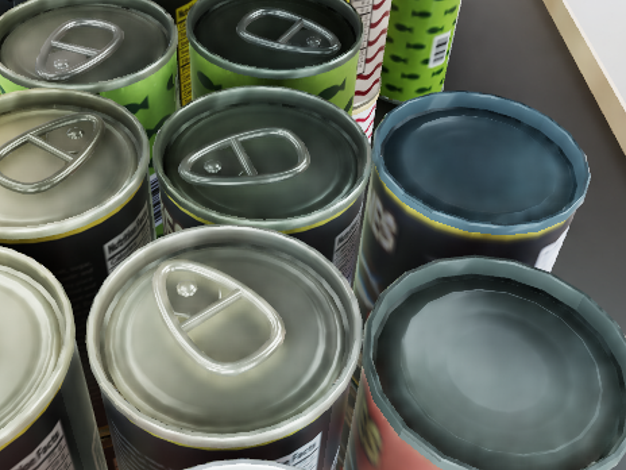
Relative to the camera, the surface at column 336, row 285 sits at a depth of 6.4 inches.
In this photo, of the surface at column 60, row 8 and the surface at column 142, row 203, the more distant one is the surface at column 60, row 8.
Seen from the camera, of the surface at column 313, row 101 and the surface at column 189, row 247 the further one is the surface at column 313, row 101.
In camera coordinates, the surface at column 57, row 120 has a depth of 7.6 inches.
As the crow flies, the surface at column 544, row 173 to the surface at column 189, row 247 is 3.6 inches.
